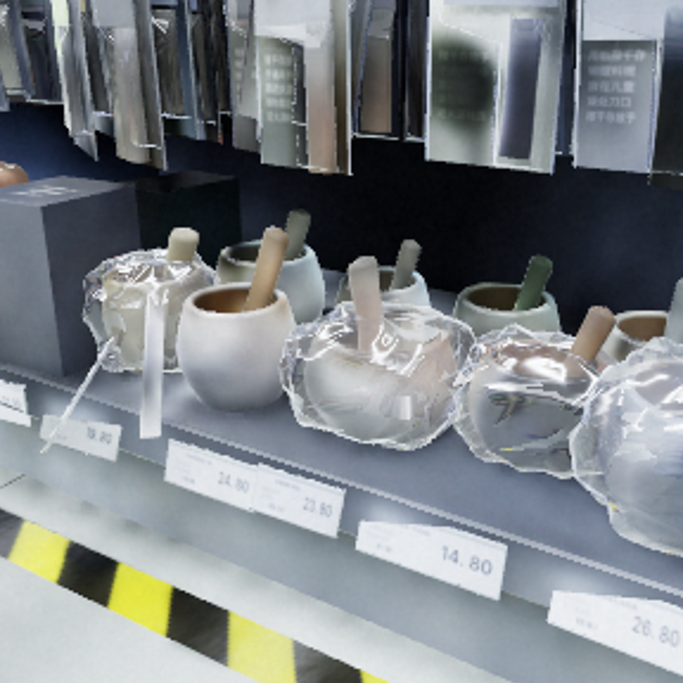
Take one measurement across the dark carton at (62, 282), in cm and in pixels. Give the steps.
Real size: about 21.5 cm
Endpoints: (46, 178), (77, 372)
Size in the image = sqrt((77 - 46)^2 + (372 - 178)^2) = 196 px
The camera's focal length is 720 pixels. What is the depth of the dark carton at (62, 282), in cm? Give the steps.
Distance from the camera = focal length * real size / size in the image = 720 * 21.5 / 196 = 79.0 cm
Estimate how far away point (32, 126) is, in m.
1.00
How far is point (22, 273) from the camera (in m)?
0.72
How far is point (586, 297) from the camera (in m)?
0.94
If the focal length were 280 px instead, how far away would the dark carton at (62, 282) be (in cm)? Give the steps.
Distance from the camera = focal length * real size / size in the image = 280 * 21.5 / 196 = 30.7 cm
